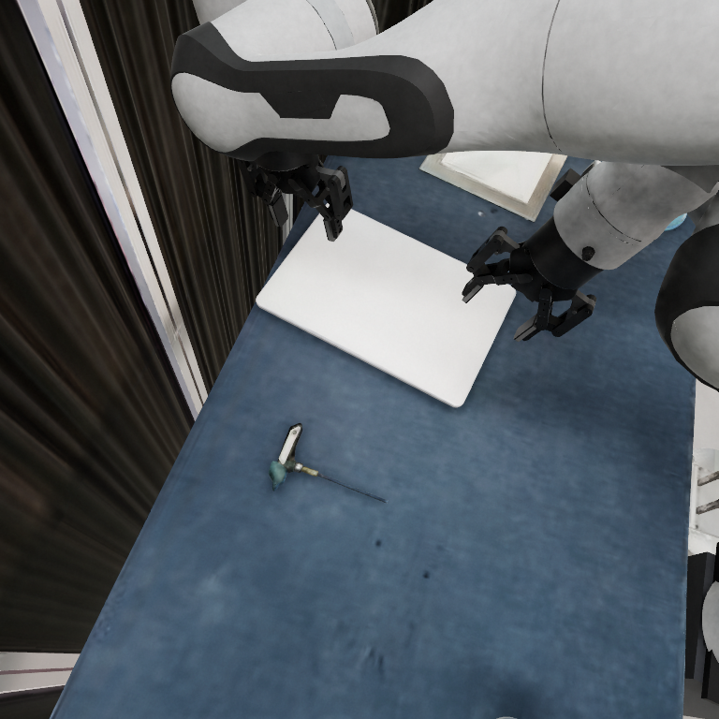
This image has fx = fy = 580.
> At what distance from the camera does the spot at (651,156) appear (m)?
0.29 meters
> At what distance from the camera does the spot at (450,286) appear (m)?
0.79 meters
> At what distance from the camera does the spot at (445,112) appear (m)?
0.33 meters
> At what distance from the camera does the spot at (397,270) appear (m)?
0.79 meters
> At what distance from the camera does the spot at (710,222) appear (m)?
0.28 meters
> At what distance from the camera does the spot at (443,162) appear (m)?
0.91 meters
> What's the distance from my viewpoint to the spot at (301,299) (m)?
0.75 meters
